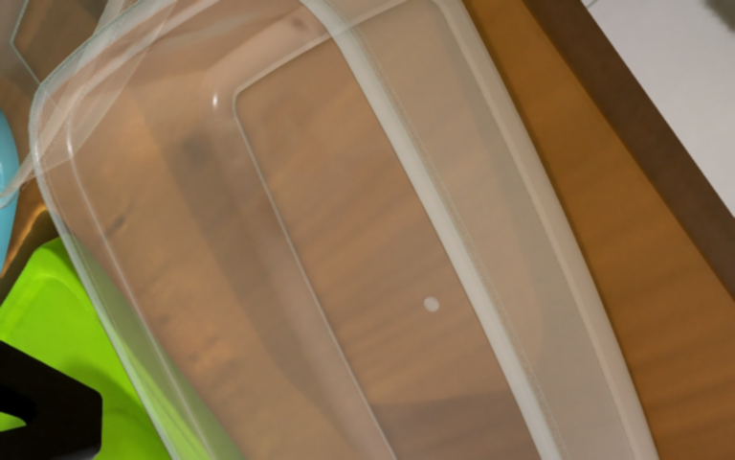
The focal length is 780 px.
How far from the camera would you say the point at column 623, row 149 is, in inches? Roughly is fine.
6
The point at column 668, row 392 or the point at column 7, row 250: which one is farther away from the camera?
point at column 7, row 250
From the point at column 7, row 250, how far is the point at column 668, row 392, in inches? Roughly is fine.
11
